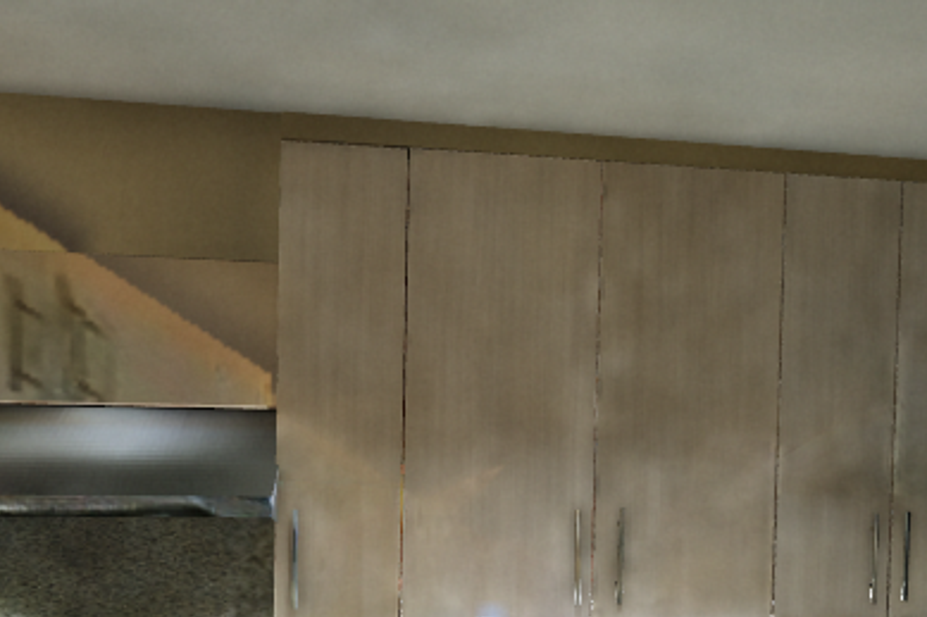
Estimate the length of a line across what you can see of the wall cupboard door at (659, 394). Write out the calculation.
Physical size ≈ 40.1 cm
Endpoints: (596, 393), (776, 398)
Size in pixels = √((776 - 596)² + (398 - 393)²) = 180 px
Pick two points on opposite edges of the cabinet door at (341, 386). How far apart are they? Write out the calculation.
Physical size ≈ 25.0 cm
Endpoints: (276, 385), (402, 387)
Size in pixels = √((402 - 276)² + (387 - 385)²) = 126 px
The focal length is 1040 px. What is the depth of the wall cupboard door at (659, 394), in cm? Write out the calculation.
Distance from the camera = focal length · physical size / size in pixels = 1040 · 40.1 / 180 = 231.7 cm
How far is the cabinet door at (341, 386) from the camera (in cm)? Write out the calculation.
Distance from the camera = focal length · physical size / size in pixels = 1040 · 25.0 / 126 = 206.3 cm
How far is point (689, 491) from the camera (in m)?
2.268
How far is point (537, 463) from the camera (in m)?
2.208
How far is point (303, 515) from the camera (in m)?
2.128
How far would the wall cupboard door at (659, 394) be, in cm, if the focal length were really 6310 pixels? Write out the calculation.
Distance from the camera = focal length · physical size / size in pixels = 6310 · 40.1 / 180 = 1405.7 cm
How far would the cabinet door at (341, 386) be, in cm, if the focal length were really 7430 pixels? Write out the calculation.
Distance from the camera = focal length · physical size / size in pixels = 7430 · 25.0 / 126 = 1474.2 cm
